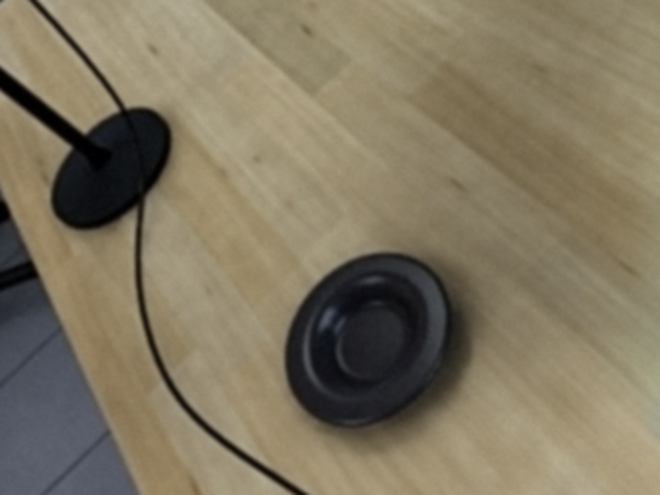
What would you say the width of the black plate is?
[A] 10.8 centimeters
[B] 5.5 centimeters
[A]

For this image, determine the depth of the black plate.
[A] 384.0 centimeters
[B] 195.6 centimeters
[C] 50.8 centimeters
[D] 99.7 centimeters
[C]

